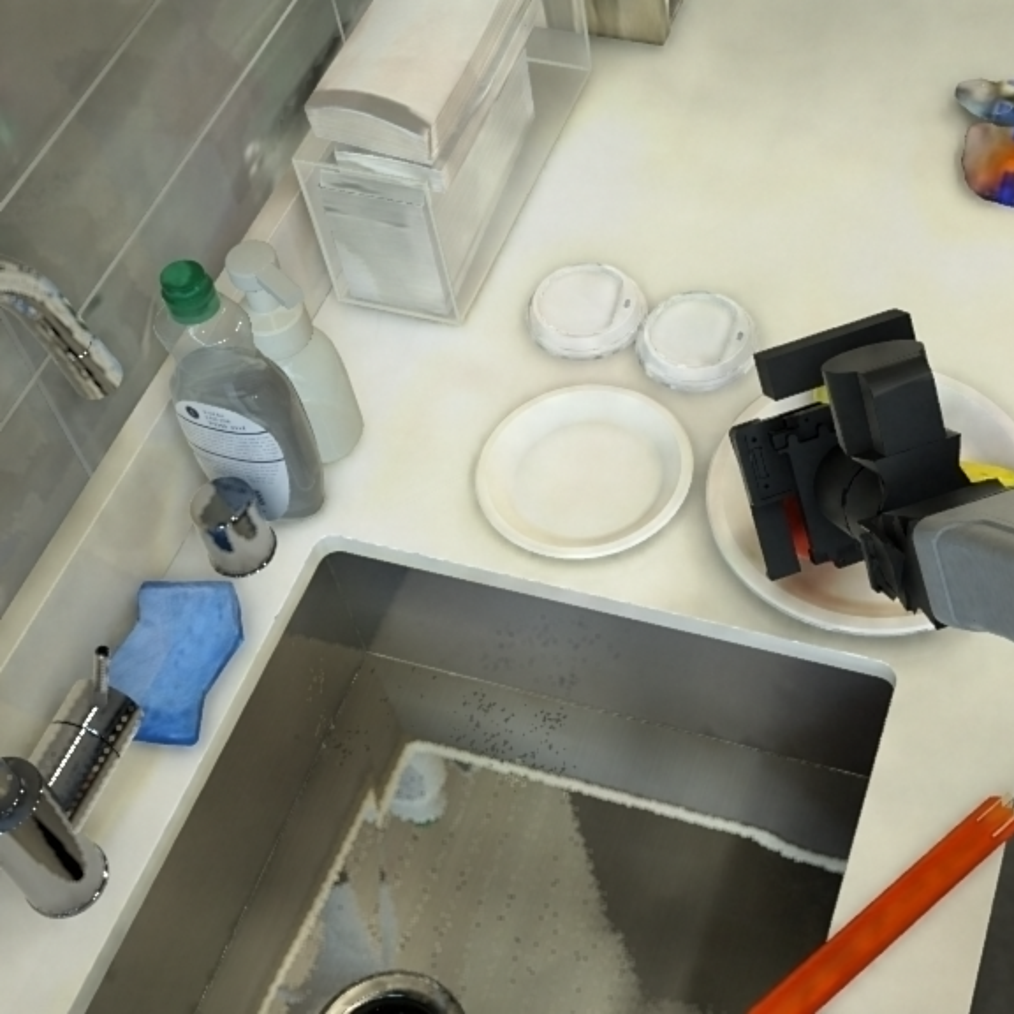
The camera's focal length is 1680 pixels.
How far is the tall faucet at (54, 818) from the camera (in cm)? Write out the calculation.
True size ≈ 13.9 cm
Edge pixels: (35, 910), (85, 679)
Apparent size = √((85 − 35)² + (910 − 679)²) = 236 px
Distance from the camera = focal length × true size ÷ apparent size = 1680 × 13.9 ÷ 236 = 98.9 cm
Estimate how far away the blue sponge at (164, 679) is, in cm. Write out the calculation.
True size ≈ 11.3 cm
Edge pixels: (139, 740), (205, 581)
Apparent size = √((205 − 139)² + (740 − 581)²) = 172 px
Distance from the camera = focal length × true size ÷ apparent size = 1680 × 11.3 ÷ 172 = 110.4 cm
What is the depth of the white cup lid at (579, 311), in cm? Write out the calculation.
True size ≈ 9.1 cm
Edge pixels: (526, 311), (647, 311)
Apparent size = 647 − 526 = 121 px
Distance from the camera = focal length × true size ÷ apparent size = 1680 × 9.1 ÷ 121 = 126.3 cm
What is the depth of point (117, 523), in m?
1.08
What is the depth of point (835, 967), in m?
0.96
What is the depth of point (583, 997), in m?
1.14
